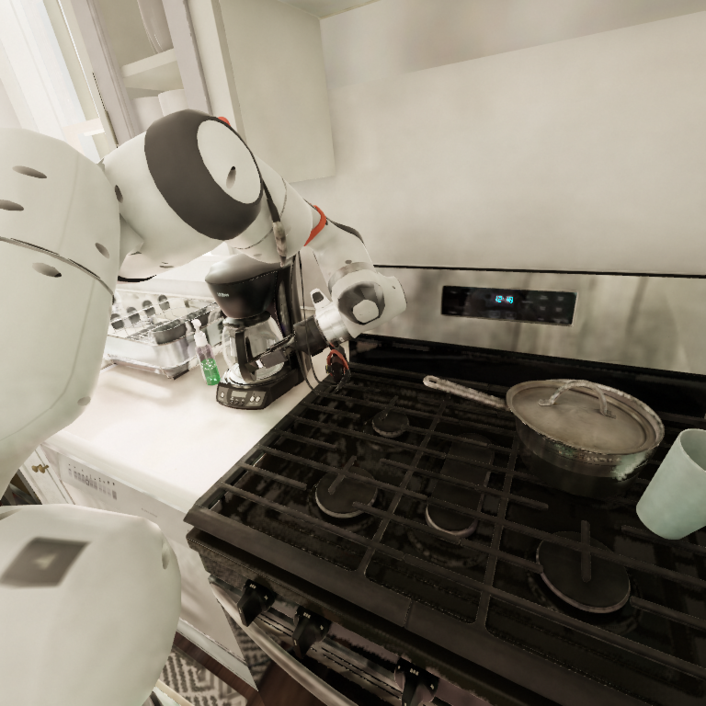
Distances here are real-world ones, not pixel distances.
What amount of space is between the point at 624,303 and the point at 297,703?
3.238 feet

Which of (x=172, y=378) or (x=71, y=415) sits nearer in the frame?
(x=71, y=415)

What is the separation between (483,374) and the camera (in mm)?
862

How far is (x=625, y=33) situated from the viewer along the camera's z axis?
0.62 meters

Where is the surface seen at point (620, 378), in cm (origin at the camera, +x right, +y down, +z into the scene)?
(51.8, 4.9, 73.8)

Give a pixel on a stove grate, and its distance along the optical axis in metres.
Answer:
[517, 671], 0.382 metres

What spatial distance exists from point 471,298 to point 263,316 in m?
0.47

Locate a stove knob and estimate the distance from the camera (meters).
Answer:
(254, 599), 0.557 meters

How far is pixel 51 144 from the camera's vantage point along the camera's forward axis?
0.25m

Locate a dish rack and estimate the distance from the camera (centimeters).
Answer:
[169, 358], 101.3 centimeters

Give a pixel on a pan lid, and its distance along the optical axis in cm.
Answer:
[620,425], 53.4 cm

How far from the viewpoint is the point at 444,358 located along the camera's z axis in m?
0.89

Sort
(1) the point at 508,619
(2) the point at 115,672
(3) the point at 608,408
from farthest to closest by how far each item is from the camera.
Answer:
(3) the point at 608,408
(1) the point at 508,619
(2) the point at 115,672

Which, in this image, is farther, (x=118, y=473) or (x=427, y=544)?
(x=118, y=473)

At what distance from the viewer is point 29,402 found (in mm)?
211

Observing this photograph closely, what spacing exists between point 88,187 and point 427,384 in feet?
1.76

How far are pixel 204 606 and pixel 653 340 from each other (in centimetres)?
116.2

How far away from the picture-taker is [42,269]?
22.4 centimetres

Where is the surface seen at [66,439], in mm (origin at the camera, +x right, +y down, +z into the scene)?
(-652, 198, 867)

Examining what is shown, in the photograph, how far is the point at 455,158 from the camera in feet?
2.69

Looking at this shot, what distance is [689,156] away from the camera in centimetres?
64.9
